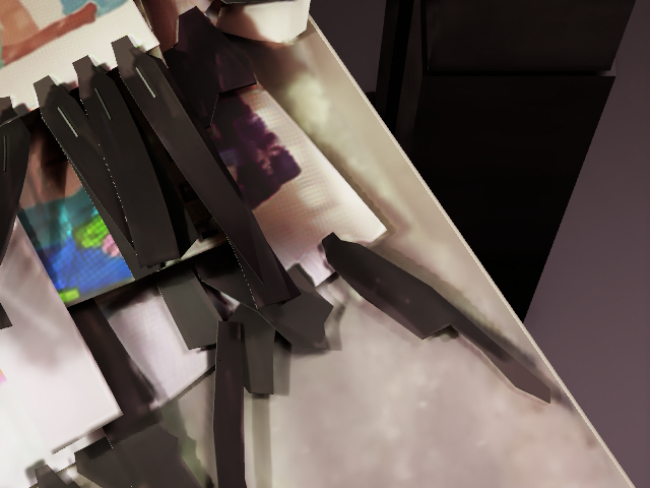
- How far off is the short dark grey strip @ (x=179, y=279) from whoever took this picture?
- The short dark grey strip @ (x=179, y=279) sits about 630 mm away.
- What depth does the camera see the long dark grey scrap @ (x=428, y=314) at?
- 628 mm from the camera.
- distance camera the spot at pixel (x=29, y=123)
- The spot at pixel (x=29, y=123) sits about 638 mm away.
